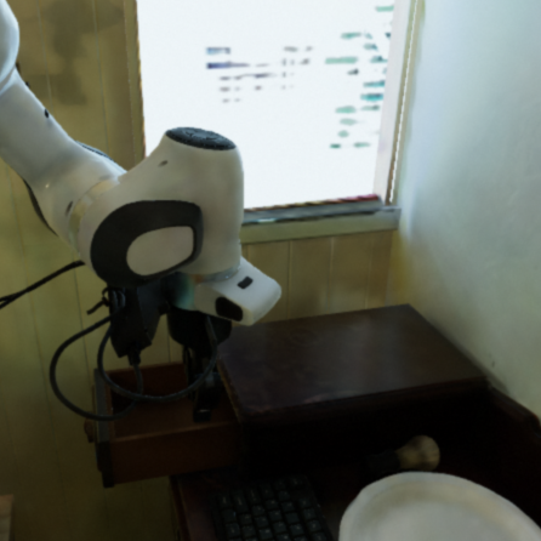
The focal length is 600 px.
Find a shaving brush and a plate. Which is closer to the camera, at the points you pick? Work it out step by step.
Shaving brush: pixel (427, 449), depth ~ 85.3 cm
Plate: pixel (437, 539), depth ~ 73.9 cm
Comparison: 73.9 < 85.3
Closer: plate
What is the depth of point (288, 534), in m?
0.746
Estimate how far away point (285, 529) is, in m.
0.753
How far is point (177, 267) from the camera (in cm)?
56.0
